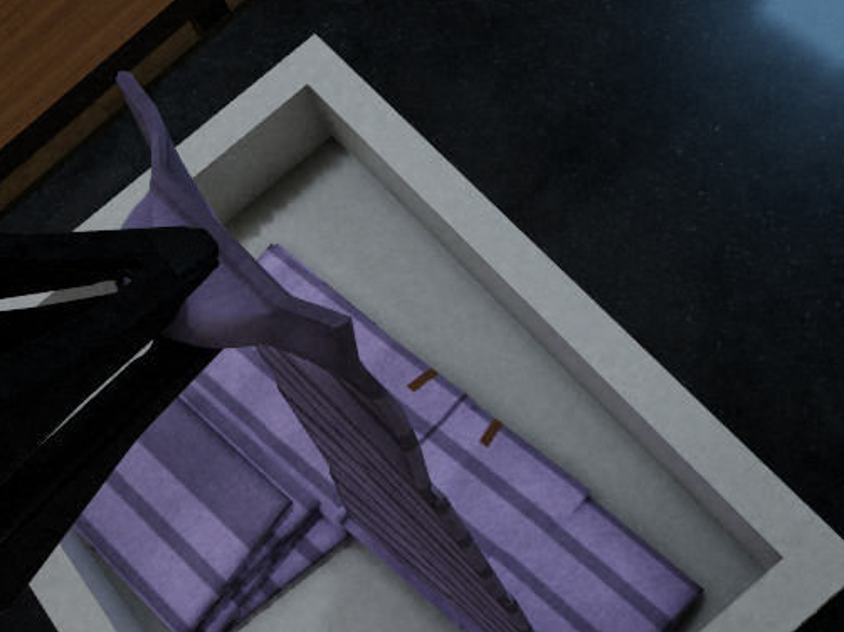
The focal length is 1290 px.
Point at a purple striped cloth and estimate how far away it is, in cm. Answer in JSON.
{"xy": [587, 602], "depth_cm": 56.1}
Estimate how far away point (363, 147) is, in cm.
66.3
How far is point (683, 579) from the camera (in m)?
0.568
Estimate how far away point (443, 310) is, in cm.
65.8
